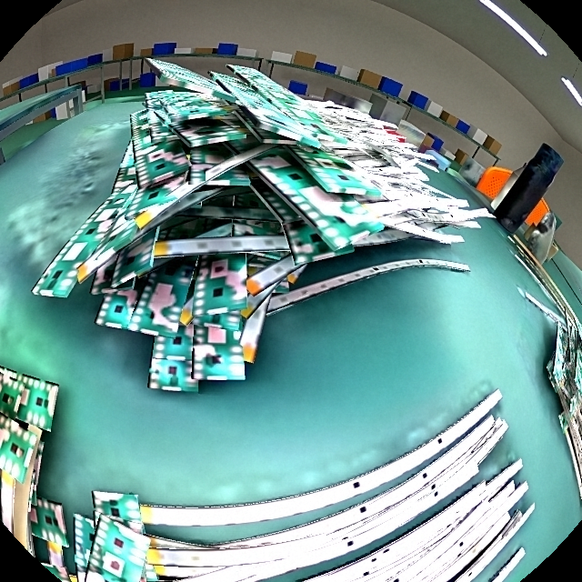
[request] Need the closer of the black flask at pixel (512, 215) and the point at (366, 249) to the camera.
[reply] point at (366, 249)
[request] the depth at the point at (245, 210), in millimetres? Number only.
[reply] 118
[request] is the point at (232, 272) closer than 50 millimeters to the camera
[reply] no
